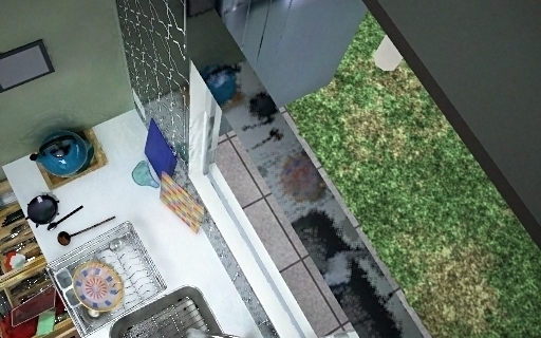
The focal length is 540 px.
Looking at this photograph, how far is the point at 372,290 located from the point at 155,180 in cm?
167.7

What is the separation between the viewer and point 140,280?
7.575ft

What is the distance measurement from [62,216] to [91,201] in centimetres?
13.5

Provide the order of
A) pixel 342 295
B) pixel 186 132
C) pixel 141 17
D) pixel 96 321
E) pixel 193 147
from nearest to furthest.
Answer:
pixel 342 295
pixel 141 17
pixel 186 132
pixel 193 147
pixel 96 321

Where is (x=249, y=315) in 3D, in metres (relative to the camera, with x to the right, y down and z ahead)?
(-0.089, 0.635, 2.326)

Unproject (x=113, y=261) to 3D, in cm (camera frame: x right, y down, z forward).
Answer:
(-68.0, 40.1, 232.0)

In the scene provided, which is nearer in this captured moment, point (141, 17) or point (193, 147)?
point (141, 17)

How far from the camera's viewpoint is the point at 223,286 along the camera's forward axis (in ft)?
7.716

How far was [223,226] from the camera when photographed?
2102 mm

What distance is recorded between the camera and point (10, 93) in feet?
6.489

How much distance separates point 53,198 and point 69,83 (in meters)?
0.535

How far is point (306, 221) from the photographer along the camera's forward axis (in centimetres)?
111.2

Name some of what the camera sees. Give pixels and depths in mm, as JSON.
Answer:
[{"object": "dark red container", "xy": [45, 310], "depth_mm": 2277}, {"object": "silver dish rack", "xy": [84, 336], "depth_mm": 2082}, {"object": "blue kettle", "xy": [67, 166], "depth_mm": 2300}, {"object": "painted plate", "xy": [92, 289], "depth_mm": 2176}, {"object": "dark blue board", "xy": [159, 158], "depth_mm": 2366}]

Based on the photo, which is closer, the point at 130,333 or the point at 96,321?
the point at 96,321

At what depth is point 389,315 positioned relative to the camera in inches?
37.40

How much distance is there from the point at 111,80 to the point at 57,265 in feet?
2.623

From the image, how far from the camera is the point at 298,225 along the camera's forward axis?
1.175 metres

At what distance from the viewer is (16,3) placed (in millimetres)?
1618
